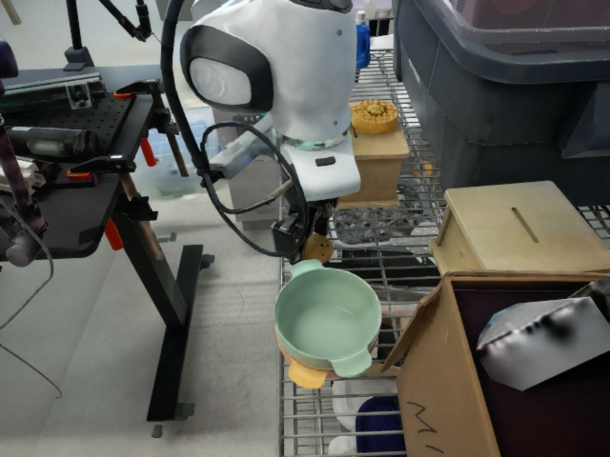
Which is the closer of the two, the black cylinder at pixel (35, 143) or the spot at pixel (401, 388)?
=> The spot at pixel (401, 388).
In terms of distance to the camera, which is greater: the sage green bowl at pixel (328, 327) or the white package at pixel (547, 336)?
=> The sage green bowl.
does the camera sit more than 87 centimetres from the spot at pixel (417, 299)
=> Yes.
